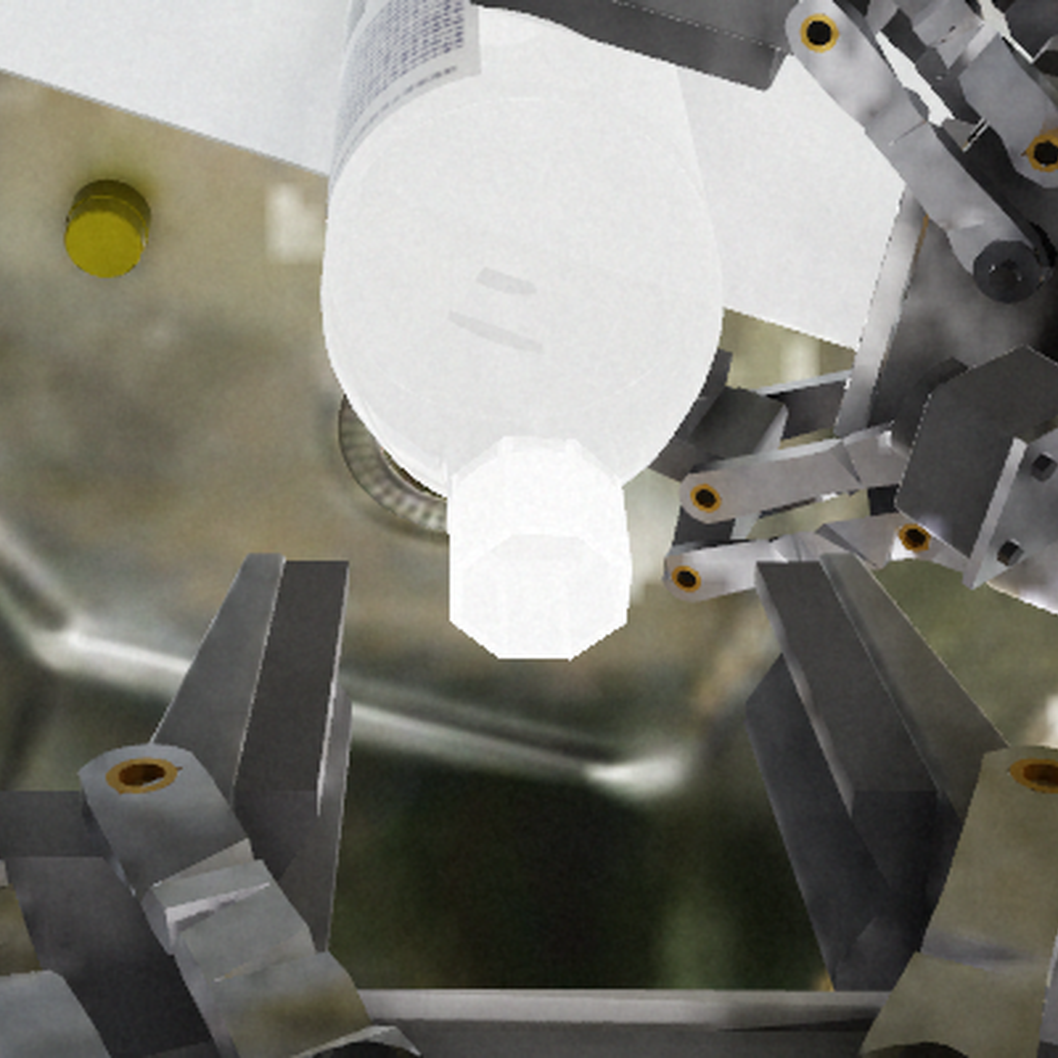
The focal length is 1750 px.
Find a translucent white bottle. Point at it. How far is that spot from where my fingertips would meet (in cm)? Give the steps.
Where the fingertips would meet: at (548, 635), depth ≈ 21.2 cm
Translucent white bottle: at (527, 353), depth ≈ 24.6 cm
Ahead = object depth - fingertip depth = 24.6 - 21.2 = 3.4 cm
Right of the fingertips ≈ -0.1 cm
Down from the fingertips ≈ -3.8 cm
Total distance = √(ahead² + right² + down²) = √(3.4² + (-0.1)² + (-3.8)²) = 5.1 cm
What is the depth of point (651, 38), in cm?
28.4
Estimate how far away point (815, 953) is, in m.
0.698
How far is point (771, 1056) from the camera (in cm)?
12.0
